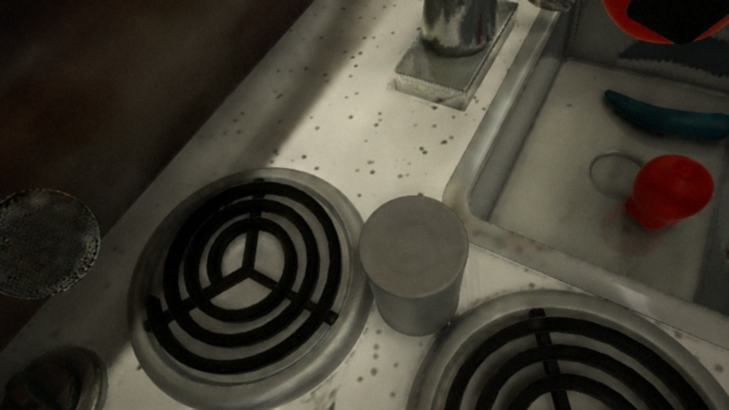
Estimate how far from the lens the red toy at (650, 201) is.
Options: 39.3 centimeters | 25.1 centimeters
25.1 centimeters
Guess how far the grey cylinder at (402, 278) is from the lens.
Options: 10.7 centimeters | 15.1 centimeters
15.1 centimeters
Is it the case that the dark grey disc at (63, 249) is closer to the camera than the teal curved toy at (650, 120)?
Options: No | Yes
Yes
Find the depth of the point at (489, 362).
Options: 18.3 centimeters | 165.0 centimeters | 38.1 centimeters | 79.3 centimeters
18.3 centimeters
